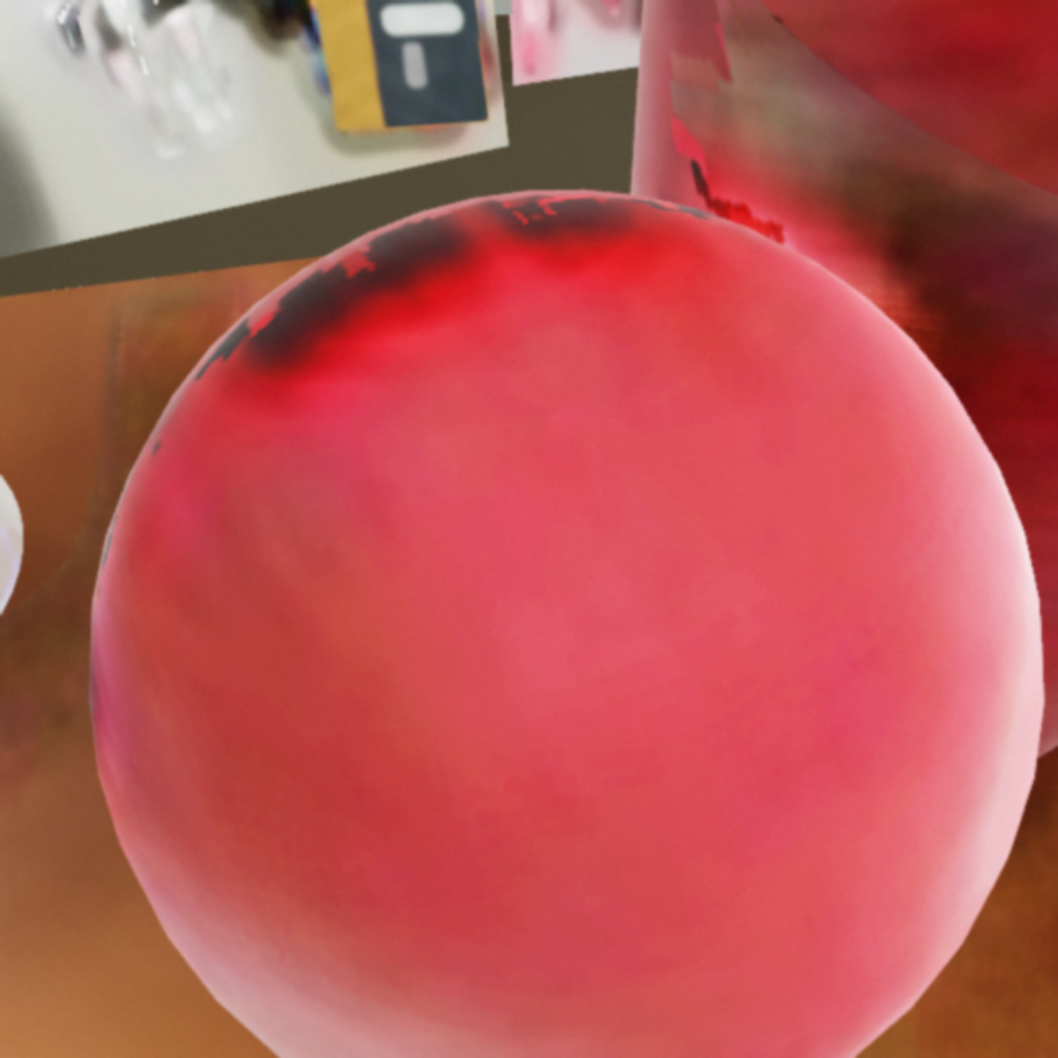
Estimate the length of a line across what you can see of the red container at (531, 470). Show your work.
Real size ~ 5.9 cm
Opposite edges: (91, 624), (1041, 624)
Size in pixels = 1041 - 91 = 950 px
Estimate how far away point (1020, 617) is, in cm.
6.7
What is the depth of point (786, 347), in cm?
6.2
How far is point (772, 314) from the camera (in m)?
0.064
